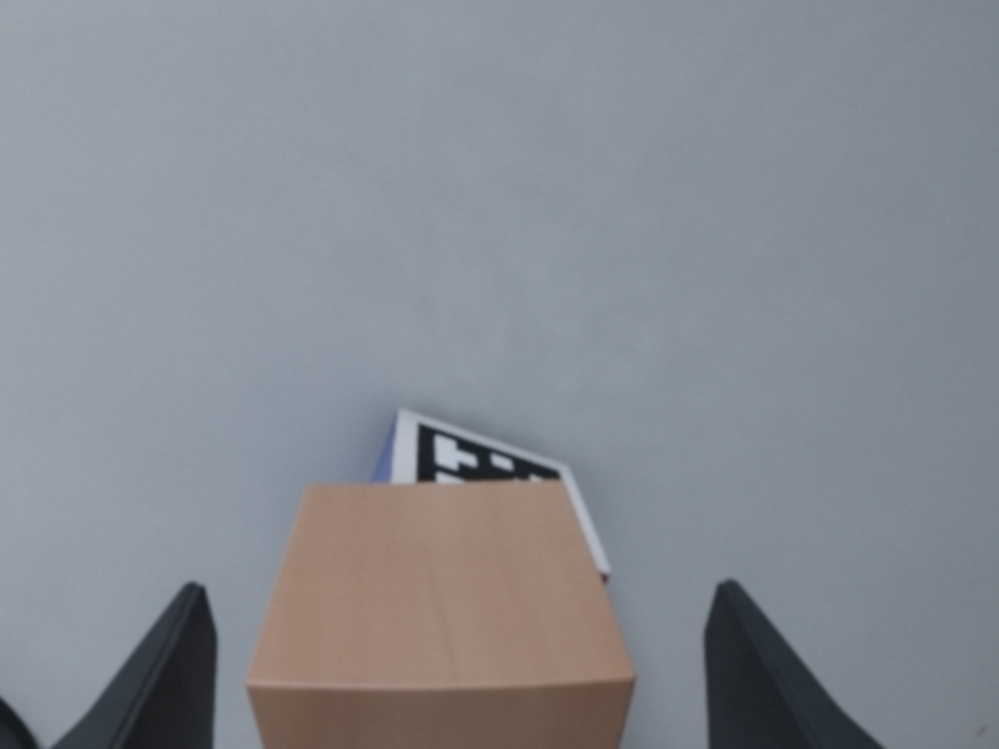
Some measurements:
- Is it a move to the right to line the TCP up with point <200, 577>? Write 1 for yes and 0 for no.
= 0
- What's the camera's distance to point <200, 577> (millimetres)? Digits only.
= 158
